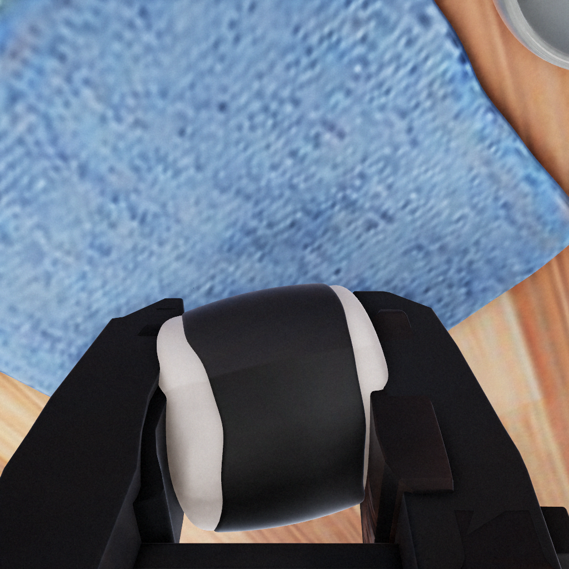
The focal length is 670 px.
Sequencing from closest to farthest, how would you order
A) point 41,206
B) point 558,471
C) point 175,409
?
point 175,409 → point 41,206 → point 558,471

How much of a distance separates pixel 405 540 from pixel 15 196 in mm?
81

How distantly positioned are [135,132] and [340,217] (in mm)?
40

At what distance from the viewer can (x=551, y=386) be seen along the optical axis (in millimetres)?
175

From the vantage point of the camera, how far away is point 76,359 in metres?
0.13

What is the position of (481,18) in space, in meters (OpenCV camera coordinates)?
(0.033, -0.045, 0.113)

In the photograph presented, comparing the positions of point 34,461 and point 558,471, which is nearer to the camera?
point 34,461

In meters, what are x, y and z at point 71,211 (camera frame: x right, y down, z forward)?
(-0.036, -0.013, 0.115)

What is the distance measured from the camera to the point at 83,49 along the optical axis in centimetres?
9.9

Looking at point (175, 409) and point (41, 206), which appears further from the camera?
point (41, 206)

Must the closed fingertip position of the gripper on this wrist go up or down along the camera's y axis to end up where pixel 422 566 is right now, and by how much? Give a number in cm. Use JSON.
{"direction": "down", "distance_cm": 1.7}

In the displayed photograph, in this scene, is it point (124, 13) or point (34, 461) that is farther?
point (124, 13)

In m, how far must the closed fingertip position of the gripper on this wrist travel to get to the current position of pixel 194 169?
0.03

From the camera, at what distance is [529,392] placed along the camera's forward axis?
17.5 centimetres

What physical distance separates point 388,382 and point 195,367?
2.6 centimetres

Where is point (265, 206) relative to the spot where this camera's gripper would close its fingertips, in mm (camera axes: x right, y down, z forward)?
(-1, -26, 9)

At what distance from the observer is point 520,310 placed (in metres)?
0.16

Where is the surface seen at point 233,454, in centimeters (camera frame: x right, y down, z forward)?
(-0.7, 2.2, 8.6)

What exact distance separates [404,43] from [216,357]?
58mm

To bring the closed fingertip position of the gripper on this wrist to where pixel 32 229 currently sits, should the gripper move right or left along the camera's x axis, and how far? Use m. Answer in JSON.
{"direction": "left", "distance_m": 0.041}

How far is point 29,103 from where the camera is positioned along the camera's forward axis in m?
0.10

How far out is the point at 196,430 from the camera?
0.282ft

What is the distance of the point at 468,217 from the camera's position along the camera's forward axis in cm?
12.9

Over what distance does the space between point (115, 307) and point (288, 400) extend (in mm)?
54

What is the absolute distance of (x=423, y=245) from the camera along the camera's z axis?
131mm

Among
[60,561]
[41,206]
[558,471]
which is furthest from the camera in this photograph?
[558,471]
